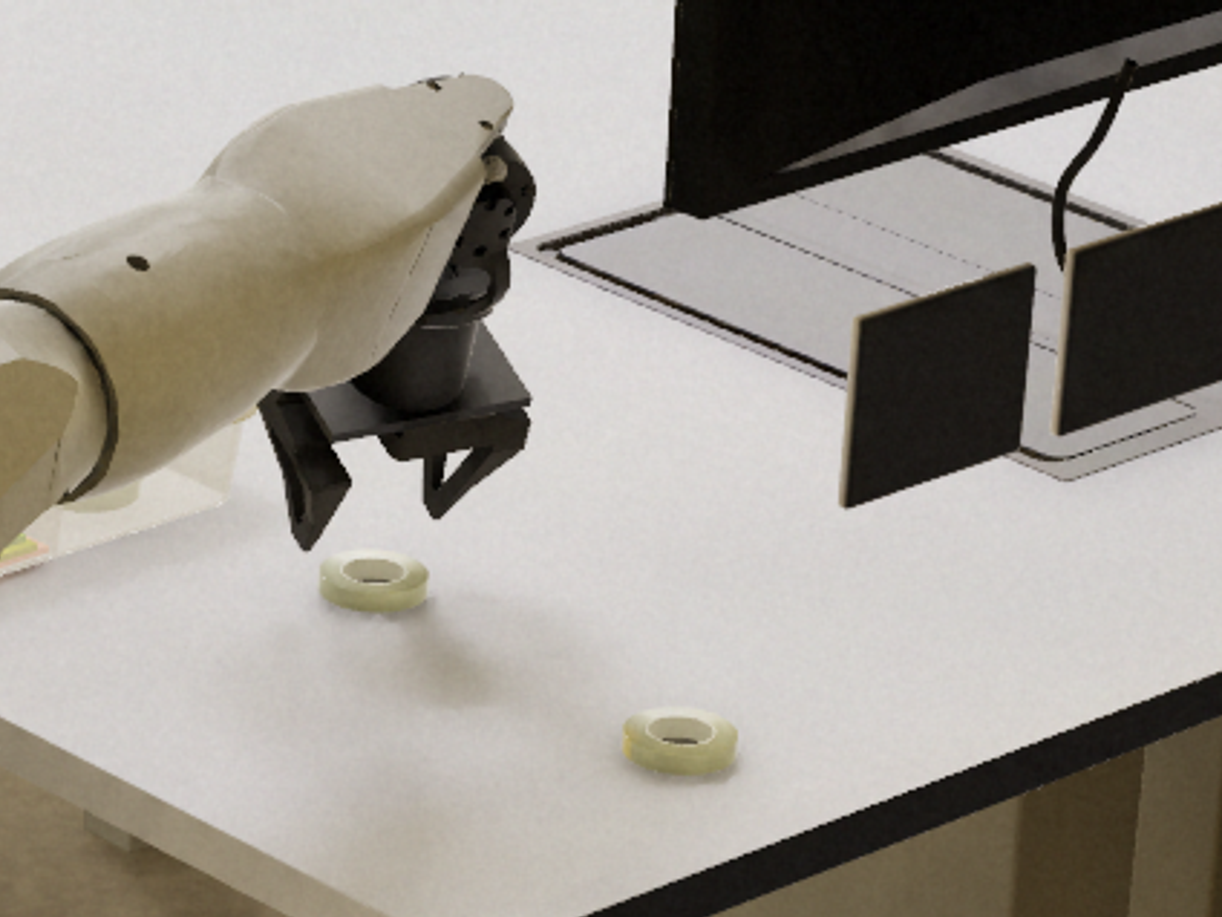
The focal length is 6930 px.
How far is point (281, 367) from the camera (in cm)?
293.3
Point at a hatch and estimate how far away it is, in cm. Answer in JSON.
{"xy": [710, 252], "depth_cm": 369.5}
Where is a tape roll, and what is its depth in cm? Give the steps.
Position in the image: (378, 595)
Opposite edges: (317, 582), (429, 582)
Size in the image = 429 - 317 = 112 px
Physical size ≈ 5.3 cm
Depth = focal length * physical size / size in the image = 6930 * 5.3 / 112 = 327.9 cm
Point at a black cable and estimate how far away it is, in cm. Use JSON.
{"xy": [1099, 131], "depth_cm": 311.8}
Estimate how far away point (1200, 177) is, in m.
3.855
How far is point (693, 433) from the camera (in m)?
3.464
